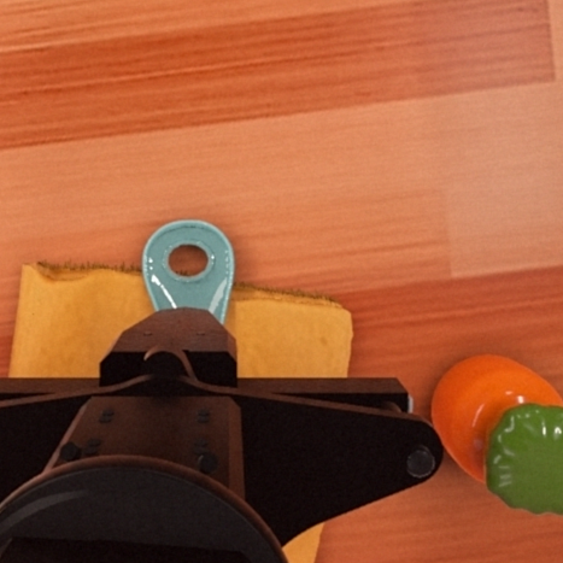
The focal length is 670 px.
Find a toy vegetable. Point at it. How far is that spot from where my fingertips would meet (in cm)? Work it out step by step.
Where the fingertips would meet: pixel (185, 350), depth ≈ 19.0 cm
Toy vegetable: pixel (470, 416), depth ≈ 20.5 cm
Ahead = object depth - fingertip depth = 20.5 - 19.0 = 1.5 cm
Right of the fingertips ≈ 8.6 cm
Down from the fingertips ≈ 2.3 cm
Total distance = √(ahead² + right² + down²) = √(1.5² + 8.6² + 2.3²) = 9.0 cm
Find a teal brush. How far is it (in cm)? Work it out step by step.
Pixel: (180, 293)
Opposite edges: (142, 258), (233, 277)
Apparent size = √((233 - 142)² + (277 - 258)²) = 93 px
Physical size ≈ 3.0 cm
Depth = focal length × physical size / apparent size = 670 × 3.0 / 93 = 21.6 cm
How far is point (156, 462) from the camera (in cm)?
7.3
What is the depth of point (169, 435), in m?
0.10
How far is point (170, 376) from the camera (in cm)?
12.3
